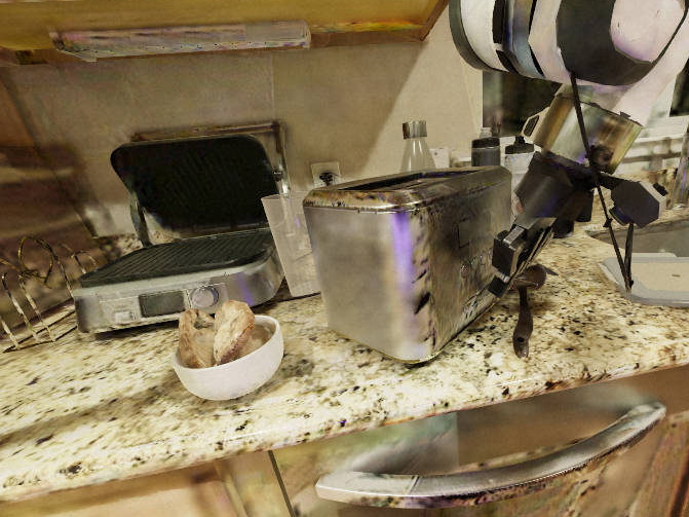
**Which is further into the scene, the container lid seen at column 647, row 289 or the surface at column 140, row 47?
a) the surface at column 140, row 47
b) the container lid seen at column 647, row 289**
a) the surface at column 140, row 47

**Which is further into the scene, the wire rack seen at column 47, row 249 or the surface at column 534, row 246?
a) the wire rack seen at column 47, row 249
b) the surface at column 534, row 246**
a) the wire rack seen at column 47, row 249

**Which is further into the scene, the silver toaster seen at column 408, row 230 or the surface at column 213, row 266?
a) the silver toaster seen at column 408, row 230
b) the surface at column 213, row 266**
b) the surface at column 213, row 266

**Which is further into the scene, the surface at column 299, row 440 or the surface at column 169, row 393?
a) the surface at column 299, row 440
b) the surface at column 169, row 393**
b) the surface at column 169, row 393

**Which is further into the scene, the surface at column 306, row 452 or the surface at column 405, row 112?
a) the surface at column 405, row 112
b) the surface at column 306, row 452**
a) the surface at column 405, row 112

